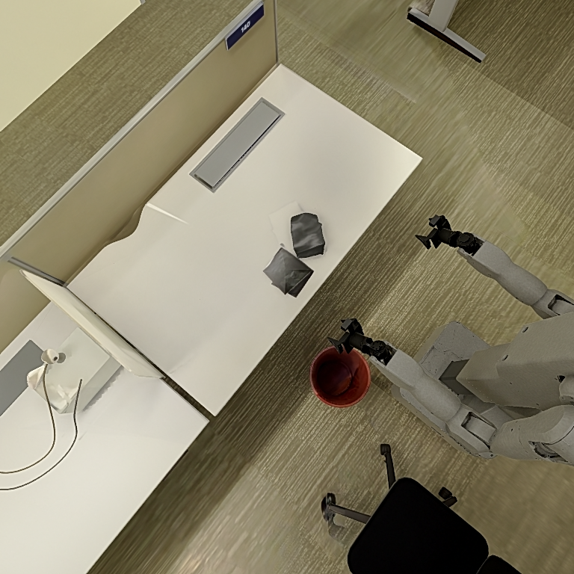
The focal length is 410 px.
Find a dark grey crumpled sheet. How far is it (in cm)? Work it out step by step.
Location: (308, 244)
Edges: (303, 213), (311, 256)
Span in the image = sqrt((311 - 303)**2 + (256 - 213)**2) = 44 px
Real span ~ 18.8 cm
Depth = focal length * real span / span in the image = 410 * 18.8 / 44 = 175.2 cm
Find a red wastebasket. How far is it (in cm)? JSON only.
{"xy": [351, 382], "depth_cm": 227.2}
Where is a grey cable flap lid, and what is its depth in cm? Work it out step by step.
Location: (218, 163)
Edges: (203, 180), (271, 108)
Span in the image = sqrt((271 - 203)**2 + (180 - 108)**2) = 99 px
Real span ~ 45.6 cm
Depth = focal length * real span / span in the image = 410 * 45.6 / 99 = 188.8 cm
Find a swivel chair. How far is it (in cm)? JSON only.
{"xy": [438, 534], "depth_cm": 168.2}
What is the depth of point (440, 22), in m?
2.75
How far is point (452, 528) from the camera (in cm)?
169.1
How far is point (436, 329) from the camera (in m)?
2.25
